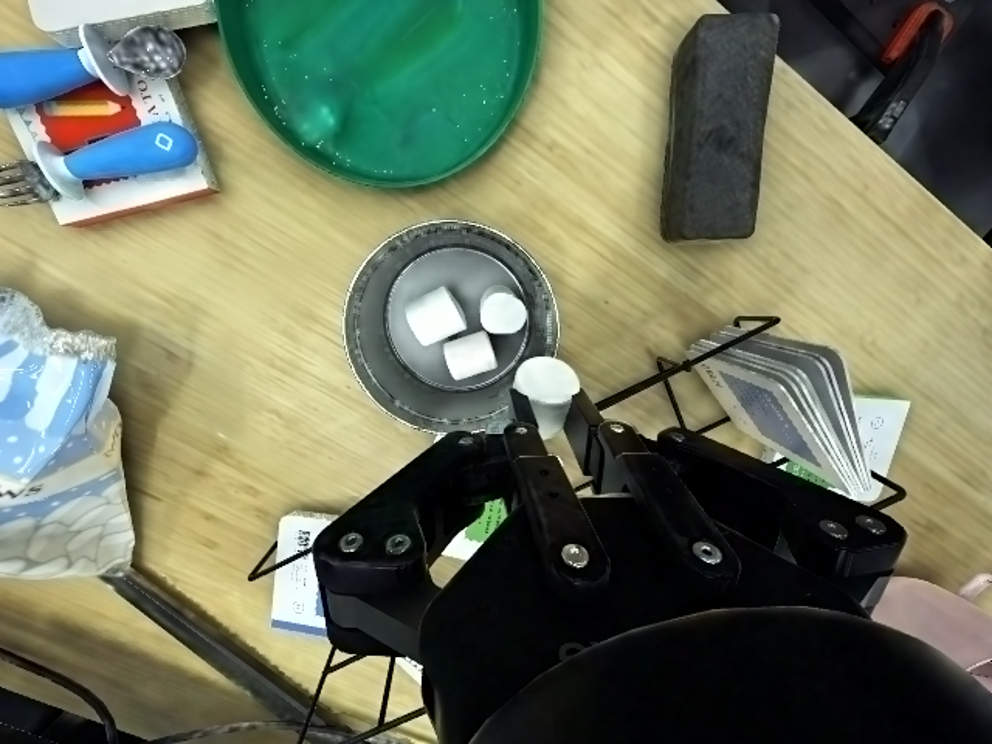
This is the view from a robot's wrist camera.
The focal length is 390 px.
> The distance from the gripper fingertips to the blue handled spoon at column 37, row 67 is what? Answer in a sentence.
It measures 33.1 centimetres.
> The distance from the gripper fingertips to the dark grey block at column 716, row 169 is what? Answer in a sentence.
It measures 19.5 centimetres.
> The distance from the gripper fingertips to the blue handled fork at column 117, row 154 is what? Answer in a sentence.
It measures 28.4 centimetres.
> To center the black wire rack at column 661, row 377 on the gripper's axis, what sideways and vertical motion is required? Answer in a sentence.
The gripper should go 8.8 centimetres to the right and 1.3 centimetres down.
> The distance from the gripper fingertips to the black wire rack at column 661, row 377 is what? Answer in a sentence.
It measures 11.2 centimetres.
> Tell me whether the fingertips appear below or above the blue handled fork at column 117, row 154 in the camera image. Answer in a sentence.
In the camera image, the fingertips are below the blue handled fork at column 117, row 154.
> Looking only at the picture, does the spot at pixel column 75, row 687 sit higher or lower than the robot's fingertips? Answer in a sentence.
In the picture, the spot at pixel column 75, row 687 appears lower than the robot's fingertips.
